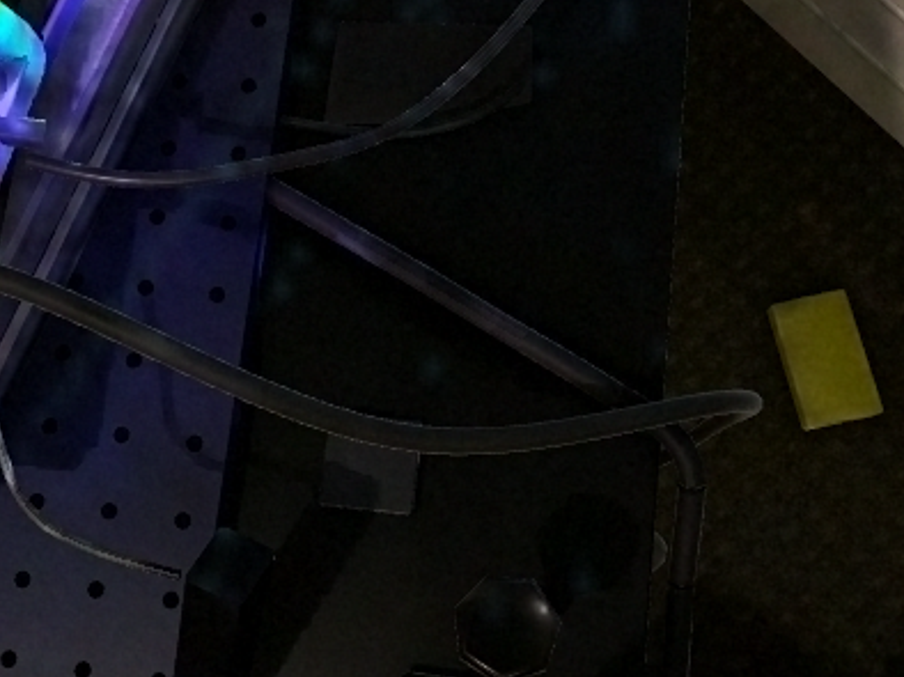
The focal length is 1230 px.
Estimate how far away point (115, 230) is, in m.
0.43
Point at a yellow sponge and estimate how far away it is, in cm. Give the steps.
Location: (827, 338)
Edges: (805, 296), (843, 422)
Span in pixels = √((843 − 805)² + (422 − 296)²) = 132 px
Real span ≈ 11.6 cm
Distance = focal length × real span ÷ span in pixels = 1230 × 11.6 ÷ 132 = 108.1 cm
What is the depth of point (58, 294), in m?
0.33
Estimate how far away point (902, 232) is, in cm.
113.3
